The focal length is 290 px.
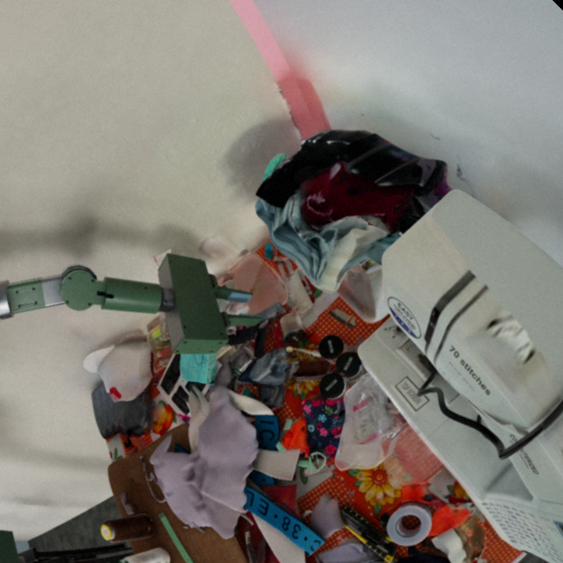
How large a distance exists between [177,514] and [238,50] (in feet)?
2.76

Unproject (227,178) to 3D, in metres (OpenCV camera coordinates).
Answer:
(-0.103, -0.201, 0.534)

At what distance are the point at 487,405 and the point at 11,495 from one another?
6.096ft

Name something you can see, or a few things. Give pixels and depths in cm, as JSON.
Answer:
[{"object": "white fabric strip", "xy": [289, 559], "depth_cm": 30.1}, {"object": "clear plastic packaging", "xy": [378, 420], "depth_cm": 38.5}, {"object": "white sewing machine", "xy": [500, 382], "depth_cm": 13.9}]

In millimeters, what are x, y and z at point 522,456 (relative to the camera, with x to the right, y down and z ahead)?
(186, 124, 137)

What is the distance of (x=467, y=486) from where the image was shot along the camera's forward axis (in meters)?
0.25

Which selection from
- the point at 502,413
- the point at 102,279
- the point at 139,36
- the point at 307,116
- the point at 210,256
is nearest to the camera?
the point at 502,413

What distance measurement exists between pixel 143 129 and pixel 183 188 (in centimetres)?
13.7

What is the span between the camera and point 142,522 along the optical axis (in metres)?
0.39

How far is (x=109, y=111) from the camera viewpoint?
338 mm

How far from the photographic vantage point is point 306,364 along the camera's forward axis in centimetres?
49.1

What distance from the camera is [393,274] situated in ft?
0.69

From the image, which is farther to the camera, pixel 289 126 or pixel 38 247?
pixel 289 126

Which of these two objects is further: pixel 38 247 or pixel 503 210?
pixel 38 247

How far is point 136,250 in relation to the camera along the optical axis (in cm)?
51.3

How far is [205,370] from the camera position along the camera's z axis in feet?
1.67

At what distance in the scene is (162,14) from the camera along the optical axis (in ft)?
0.92

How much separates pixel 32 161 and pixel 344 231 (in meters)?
0.47
